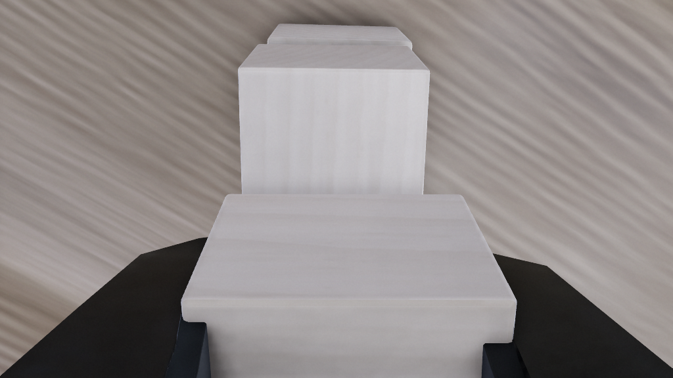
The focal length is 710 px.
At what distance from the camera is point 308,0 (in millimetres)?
163

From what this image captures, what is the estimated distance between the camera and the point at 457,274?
2.69 inches

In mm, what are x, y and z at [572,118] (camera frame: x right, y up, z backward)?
(57, 17, -172)

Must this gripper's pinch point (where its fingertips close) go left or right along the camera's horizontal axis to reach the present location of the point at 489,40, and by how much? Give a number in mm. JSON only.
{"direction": "right", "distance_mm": 35}

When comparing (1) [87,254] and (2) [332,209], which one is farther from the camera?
(1) [87,254]

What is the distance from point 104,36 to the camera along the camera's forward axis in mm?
165

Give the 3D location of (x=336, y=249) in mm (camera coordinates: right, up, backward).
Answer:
(0, -6, -74)

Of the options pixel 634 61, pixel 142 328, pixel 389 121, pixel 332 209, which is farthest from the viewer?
pixel 634 61

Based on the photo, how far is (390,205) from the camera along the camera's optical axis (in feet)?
0.284

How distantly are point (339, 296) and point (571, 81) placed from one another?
124mm

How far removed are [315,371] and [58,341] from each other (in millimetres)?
23

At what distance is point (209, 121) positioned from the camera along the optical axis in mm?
172

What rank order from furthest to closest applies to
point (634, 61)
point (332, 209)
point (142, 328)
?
point (634, 61)
point (332, 209)
point (142, 328)

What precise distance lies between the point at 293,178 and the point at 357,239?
1.52 inches

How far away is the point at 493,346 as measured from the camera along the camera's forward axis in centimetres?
6.5

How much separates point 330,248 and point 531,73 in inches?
4.36

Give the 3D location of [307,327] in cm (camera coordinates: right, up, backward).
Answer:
(-0.3, -1.3, -6.5)

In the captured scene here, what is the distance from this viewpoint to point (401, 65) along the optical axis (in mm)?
111

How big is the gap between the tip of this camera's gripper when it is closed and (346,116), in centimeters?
3.6

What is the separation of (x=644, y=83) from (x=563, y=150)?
2.4 centimetres

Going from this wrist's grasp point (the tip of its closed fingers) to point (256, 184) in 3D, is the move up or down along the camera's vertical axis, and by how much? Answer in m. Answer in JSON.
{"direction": "up", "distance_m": 0.019}

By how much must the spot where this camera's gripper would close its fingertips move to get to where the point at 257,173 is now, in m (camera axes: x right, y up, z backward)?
(-0.014, 0.021, -0.023)

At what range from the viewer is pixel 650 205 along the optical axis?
0.588 feet

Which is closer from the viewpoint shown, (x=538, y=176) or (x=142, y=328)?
(x=142, y=328)

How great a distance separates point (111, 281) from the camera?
0.074m

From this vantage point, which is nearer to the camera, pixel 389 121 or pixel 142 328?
pixel 142 328
